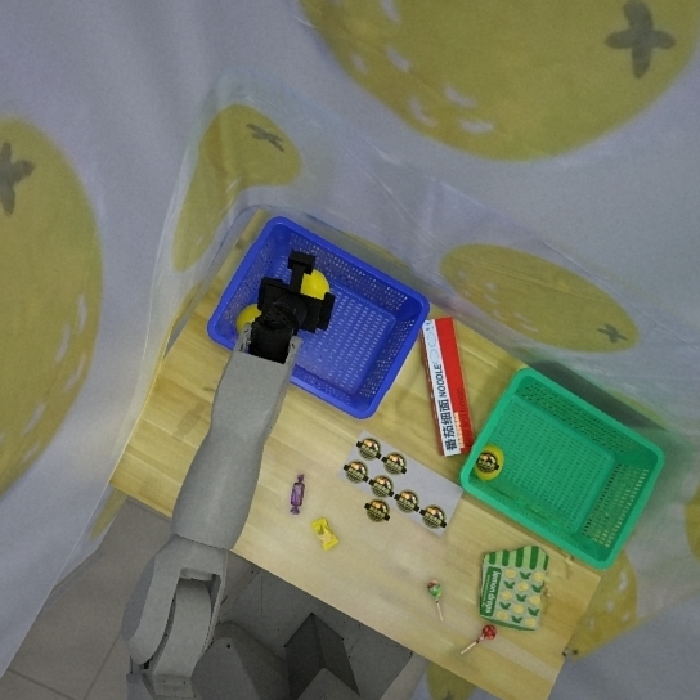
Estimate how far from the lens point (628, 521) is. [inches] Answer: 42.7in.
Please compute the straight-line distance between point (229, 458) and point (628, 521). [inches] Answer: 31.1in.
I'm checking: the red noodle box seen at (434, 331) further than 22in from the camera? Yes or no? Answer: Yes.
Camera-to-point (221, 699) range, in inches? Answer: 53.1in.
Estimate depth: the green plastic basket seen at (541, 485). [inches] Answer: 46.1in.
